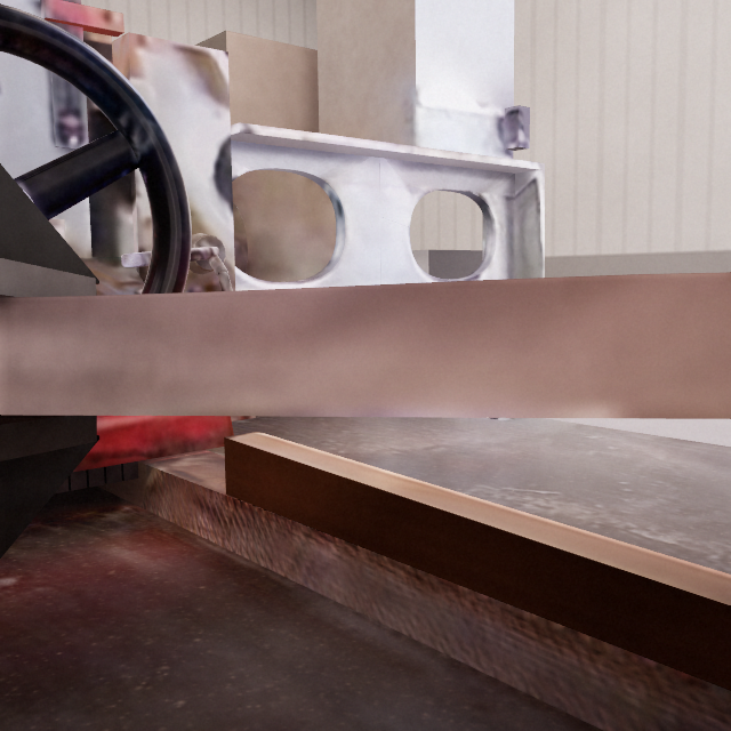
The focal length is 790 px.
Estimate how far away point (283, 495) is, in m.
0.417
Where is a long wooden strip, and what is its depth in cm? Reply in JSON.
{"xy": [665, 602], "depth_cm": 25.3}
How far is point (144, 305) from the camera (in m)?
0.128
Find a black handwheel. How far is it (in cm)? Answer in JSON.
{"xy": [54, 193], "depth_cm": 45.7}
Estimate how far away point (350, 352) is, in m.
0.115
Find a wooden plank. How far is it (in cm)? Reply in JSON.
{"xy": [374, 343], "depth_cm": 11.4}
